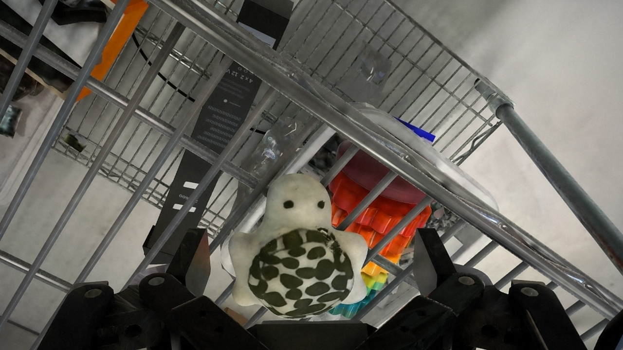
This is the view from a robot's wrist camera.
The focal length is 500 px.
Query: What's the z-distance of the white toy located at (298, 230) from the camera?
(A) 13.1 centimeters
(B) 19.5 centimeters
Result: (B)
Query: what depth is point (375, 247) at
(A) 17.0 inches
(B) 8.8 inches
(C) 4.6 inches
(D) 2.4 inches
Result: (B)
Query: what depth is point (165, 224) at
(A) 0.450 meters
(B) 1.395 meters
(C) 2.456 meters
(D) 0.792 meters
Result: (D)
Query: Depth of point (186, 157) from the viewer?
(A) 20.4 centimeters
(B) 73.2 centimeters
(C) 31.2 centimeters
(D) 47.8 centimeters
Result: (B)
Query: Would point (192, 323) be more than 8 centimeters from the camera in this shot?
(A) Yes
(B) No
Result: (A)
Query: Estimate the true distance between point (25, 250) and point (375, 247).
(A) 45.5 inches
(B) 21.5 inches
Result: (A)
